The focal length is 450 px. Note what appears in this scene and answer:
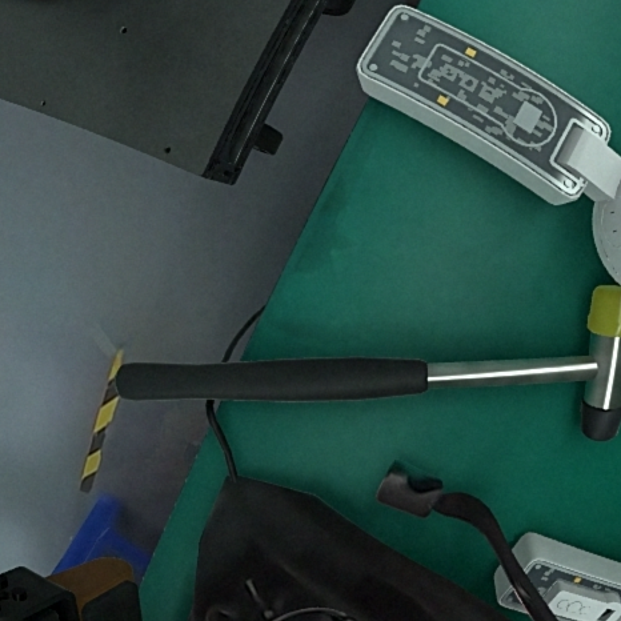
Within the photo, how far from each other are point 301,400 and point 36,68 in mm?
672

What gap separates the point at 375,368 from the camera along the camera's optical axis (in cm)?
18.9

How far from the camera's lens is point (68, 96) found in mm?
529

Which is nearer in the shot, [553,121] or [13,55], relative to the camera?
[553,121]

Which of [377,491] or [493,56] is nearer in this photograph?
[493,56]

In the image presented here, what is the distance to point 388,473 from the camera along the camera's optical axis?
0.689 feet

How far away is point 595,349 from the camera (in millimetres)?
175

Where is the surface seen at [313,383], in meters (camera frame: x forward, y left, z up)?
(0.191, -0.001, -0.031)

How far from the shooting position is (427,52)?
0.154 metres

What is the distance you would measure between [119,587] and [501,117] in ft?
0.665

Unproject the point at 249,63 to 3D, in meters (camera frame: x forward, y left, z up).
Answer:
(0.491, 0.071, 0.305)

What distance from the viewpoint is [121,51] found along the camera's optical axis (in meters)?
0.507

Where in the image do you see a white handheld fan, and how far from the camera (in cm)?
(528, 108), 14.6 cm

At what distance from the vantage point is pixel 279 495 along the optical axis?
21.5 centimetres

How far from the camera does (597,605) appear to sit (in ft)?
0.564

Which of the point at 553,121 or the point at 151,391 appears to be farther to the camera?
the point at 151,391

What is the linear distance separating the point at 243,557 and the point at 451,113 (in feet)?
0.773

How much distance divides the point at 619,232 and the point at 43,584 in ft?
0.700
